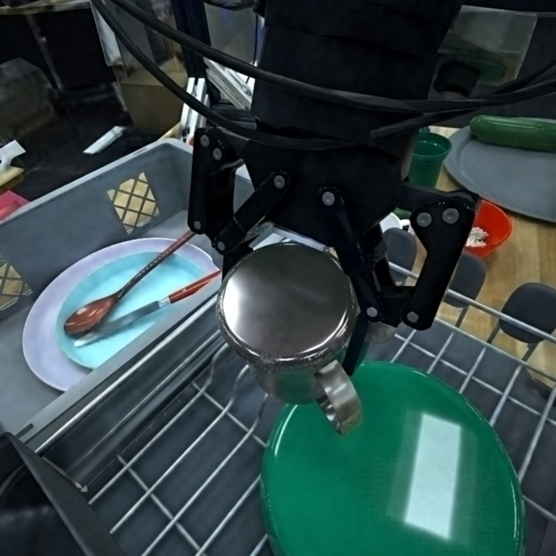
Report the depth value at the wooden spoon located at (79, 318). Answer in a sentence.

I'd estimate 18.8 in.

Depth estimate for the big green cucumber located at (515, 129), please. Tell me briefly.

26.5 in, roughly.

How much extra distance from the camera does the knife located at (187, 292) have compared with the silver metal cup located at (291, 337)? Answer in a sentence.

It's 11.0 in deeper.

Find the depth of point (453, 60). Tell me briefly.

Close to 7.6 in.

